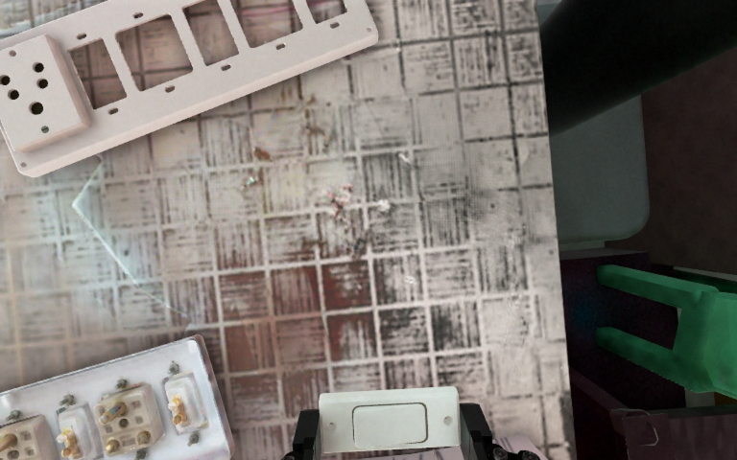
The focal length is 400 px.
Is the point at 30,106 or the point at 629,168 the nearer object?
the point at 30,106

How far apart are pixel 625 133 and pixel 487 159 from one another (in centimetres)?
69.2

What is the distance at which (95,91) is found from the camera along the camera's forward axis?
26.2 cm

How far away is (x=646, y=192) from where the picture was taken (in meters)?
0.790

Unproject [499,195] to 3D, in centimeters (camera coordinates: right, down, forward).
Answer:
(8.4, -2.3, 26.0)

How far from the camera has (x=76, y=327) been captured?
0.865ft

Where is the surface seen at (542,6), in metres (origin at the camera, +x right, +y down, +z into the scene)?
(0.341, -0.438, 0.790)

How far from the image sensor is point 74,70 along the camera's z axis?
9.39 inches

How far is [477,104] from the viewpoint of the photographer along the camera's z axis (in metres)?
0.260

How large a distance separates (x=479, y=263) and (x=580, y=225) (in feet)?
2.070

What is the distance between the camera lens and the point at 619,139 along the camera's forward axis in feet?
2.585

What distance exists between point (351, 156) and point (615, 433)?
27.45 inches

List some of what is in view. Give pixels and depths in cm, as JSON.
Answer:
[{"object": "green plastic stool", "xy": [705, 327], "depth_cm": 60.1}, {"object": "socket module", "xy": [36, 118], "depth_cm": 23.0}]

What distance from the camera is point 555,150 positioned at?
2.590 feet

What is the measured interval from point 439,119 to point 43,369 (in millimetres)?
305

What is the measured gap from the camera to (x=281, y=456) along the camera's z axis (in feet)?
0.863

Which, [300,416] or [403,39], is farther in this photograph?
[403,39]

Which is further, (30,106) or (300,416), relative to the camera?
(30,106)
